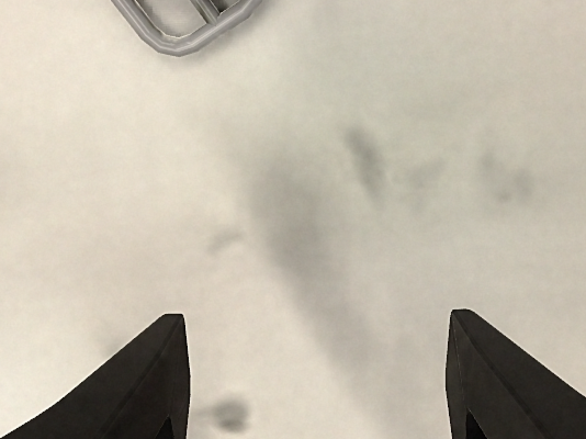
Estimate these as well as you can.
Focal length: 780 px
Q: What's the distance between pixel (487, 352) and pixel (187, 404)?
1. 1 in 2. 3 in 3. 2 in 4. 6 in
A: 3
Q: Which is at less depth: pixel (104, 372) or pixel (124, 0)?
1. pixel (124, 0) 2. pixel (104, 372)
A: 2
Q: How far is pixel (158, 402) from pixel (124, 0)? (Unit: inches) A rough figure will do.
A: 2 in
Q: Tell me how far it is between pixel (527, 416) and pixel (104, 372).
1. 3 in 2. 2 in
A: 2
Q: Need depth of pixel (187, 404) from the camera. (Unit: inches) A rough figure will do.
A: 5 in
